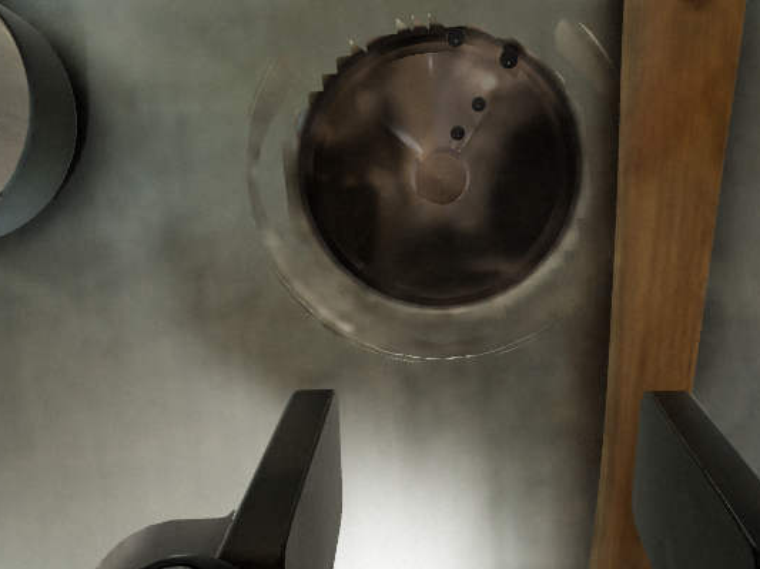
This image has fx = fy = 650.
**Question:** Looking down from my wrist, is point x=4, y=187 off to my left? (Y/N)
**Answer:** Y.

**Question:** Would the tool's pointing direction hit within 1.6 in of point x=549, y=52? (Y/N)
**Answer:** N.

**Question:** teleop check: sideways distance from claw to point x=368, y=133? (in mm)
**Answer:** About 31 mm to the left, I think.

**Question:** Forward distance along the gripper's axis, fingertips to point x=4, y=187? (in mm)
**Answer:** Approximately 82 mm.

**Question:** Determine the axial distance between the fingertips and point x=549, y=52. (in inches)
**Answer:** 4.6 in ahead.

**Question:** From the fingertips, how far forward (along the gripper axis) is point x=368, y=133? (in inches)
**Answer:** Approx. 5.1 in.

